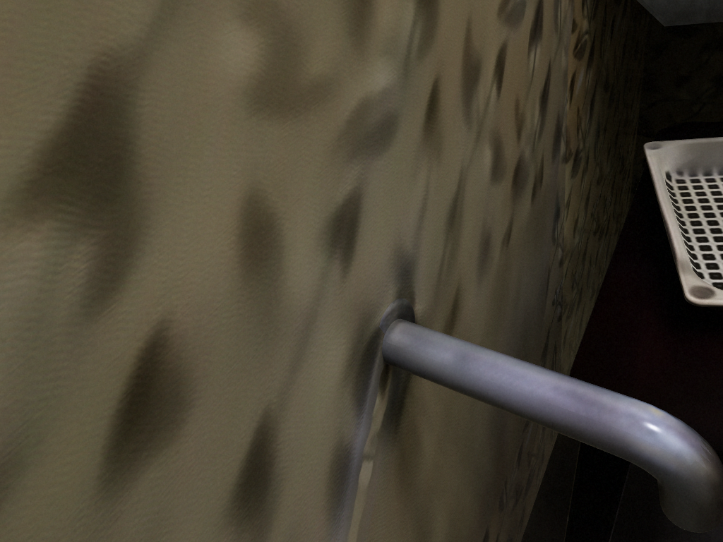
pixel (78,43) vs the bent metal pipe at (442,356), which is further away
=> the bent metal pipe at (442,356)
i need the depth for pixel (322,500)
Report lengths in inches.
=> ~11.2 in
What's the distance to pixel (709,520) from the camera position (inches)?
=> ~10.0 in
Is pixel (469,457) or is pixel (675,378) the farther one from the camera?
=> pixel (469,457)
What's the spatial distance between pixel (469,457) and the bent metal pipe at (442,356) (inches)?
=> ~9.9 in
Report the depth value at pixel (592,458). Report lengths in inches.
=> ~17.3 in
